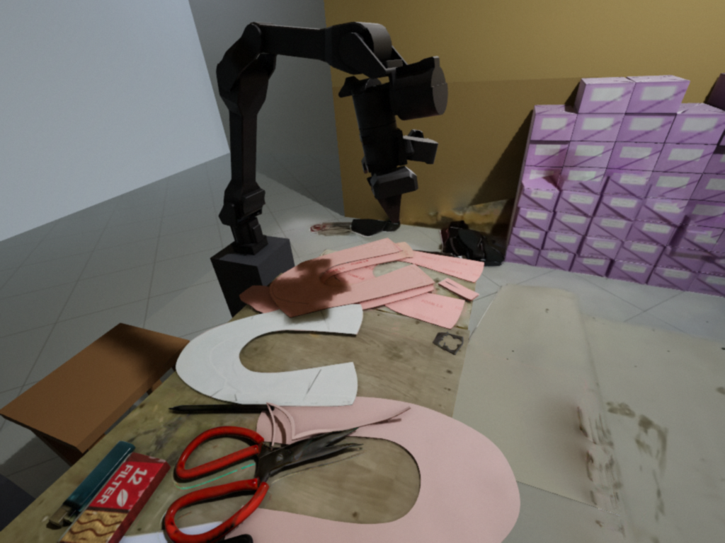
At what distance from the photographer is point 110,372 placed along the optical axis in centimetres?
79.2

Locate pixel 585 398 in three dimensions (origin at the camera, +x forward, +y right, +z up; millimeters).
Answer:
(1076, 740, -421)

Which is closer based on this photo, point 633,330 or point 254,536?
point 254,536

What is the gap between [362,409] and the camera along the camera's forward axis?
423mm

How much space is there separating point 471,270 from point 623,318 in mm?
1145

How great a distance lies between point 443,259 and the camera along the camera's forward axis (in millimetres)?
716

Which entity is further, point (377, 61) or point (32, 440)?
point (32, 440)

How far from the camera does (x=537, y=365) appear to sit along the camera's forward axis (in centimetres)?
120.0

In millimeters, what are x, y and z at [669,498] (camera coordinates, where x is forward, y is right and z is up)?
(831, 785, -581)

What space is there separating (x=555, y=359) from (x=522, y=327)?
18.7cm

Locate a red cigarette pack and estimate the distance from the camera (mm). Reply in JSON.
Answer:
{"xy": [151, 471], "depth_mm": 357}

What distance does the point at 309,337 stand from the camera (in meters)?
0.54

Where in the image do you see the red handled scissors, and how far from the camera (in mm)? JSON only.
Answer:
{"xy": [276, 454], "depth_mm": 371}

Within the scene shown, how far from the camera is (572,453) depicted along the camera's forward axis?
93.4 centimetres

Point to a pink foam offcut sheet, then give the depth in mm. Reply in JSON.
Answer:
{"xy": [339, 269], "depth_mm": 703}

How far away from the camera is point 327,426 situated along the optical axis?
40.5cm

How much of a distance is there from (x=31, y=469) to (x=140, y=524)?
42.83 inches

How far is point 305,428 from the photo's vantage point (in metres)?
0.41

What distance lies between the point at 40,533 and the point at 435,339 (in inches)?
19.97

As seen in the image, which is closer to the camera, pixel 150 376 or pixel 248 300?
pixel 248 300
